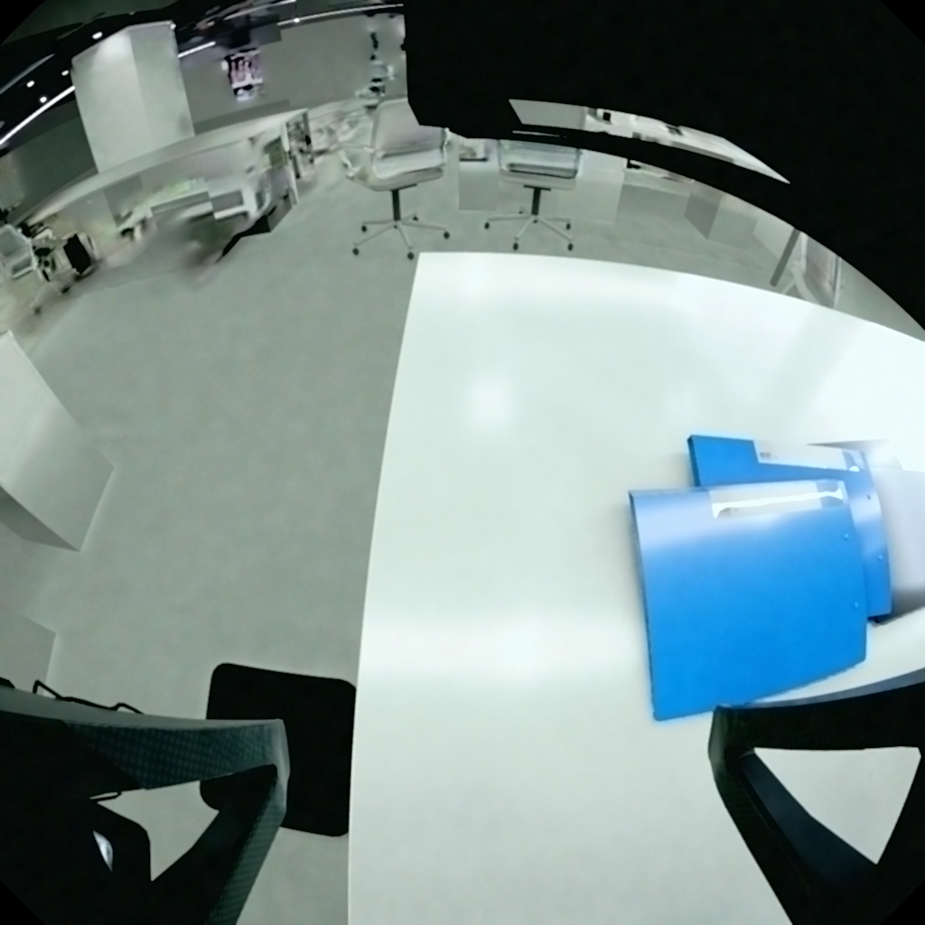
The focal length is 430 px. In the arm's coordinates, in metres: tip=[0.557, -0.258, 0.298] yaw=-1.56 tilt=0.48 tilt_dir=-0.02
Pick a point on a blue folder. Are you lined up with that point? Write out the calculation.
Blue folder: pixel (712, 559)
Where the gripper would land: (467, 738)
Error right in the picture ~ 0.245 m
Error up in the picture ~ 0.146 m
Picture right, in the arm's axes = (cos(yaw), sin(yaw)) = (cos(-1.56), sin(-1.56)) = (0.011, -1.000)
Picture up, in the arm's axes = (-sin(yaw), cos(yaw)) = (1.000, 0.011)
Move = error right * picture right + error up * picture up = 0.245 * (0.011, -1.000) + 0.146 * (1.000, 0.011) = (0.149, -0.243) m
New position = tip + move = (0.557, -0.258) + (0.149, -0.243) = (0.706, -0.501) m
Length of the move = sqrt(0.149**2 + (-0.243)**2) = 0.285 m
Lined up (within 0.02 m)? 0.285 >= 0.02, so no
